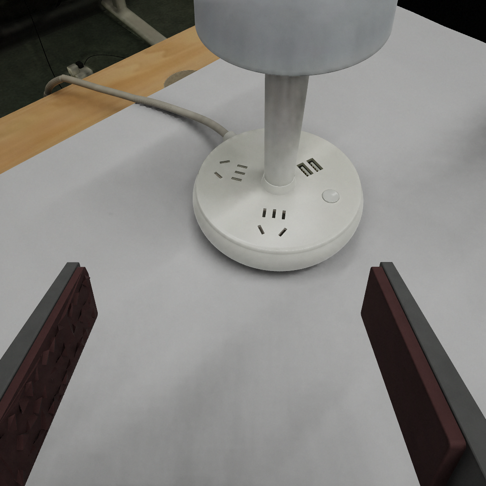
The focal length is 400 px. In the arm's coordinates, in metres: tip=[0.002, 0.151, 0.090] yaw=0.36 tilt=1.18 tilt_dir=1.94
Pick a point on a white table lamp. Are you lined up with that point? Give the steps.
White table lamp: pixel (302, 193)
Going straight down, the gripper lands at: (238, 393)
Offset right in the image ~ 0.043 m
Offset up in the image ~ 0.122 m
Image right, in the arm's axes = (cos(yaw), sin(yaw)) = (cos(0.36), sin(0.36)) = (0.936, 0.352)
Image up, in the arm's axes = (-sin(yaw), cos(yaw)) = (-0.352, 0.936)
Move = offset right * image right + offset up * image up = 0.043 * (0.936, 0.352) + 0.122 * (-0.352, 0.936) = (-0.003, 0.129) m
Target = tip + move = (0.002, 0.151) + (-0.003, 0.129) = (-0.001, 0.280) m
Length of the move = sqrt((-0.003)**2 + 0.129**2) = 0.129 m
Lined up (within 0.02 m)? 0.129 >= 0.02, so no
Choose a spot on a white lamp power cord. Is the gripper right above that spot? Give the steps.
White lamp power cord: pixel (87, 85)
Going straight down, the gripper lands at: (238, 393)
Offset right in the image ~ -0.146 m
Offset up in the image ~ 0.282 m
Image right, in the arm's axes = (cos(yaw), sin(yaw)) = (cos(0.36), sin(0.36)) = (0.936, 0.352)
Image up, in the arm's axes = (-sin(yaw), cos(yaw)) = (-0.352, 0.936)
Move = offset right * image right + offset up * image up = -0.146 * (0.936, 0.352) + 0.282 * (-0.352, 0.936) = (-0.236, 0.213) m
Target = tip + move = (0.002, 0.151) + (-0.236, 0.213) = (-0.234, 0.364) m
Length of the move = sqrt((-0.236)**2 + 0.213**2) = 0.318 m
Lined up (within 0.02 m)? 0.318 >= 0.02, so no
